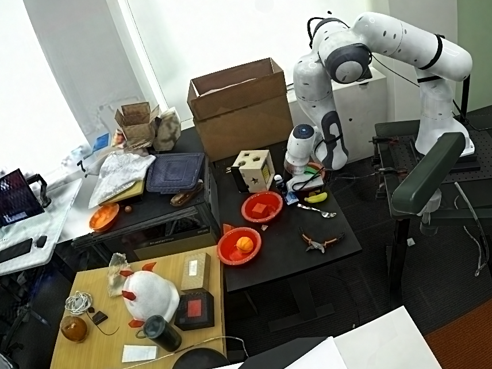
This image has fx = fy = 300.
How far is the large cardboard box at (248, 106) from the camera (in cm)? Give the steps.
Actual size ≈ 50.4 cm
Endpoints: (193, 122), (286, 95)
Size in the image = √((286 − 193)² + (122 − 95)²) = 97 px
Distance from the camera = focal length × actual size / size in the image = 300 × 50.4 / 97 = 155.9 cm
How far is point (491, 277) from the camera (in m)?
1.395
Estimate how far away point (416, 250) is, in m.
1.711
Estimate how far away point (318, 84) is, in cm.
76.5
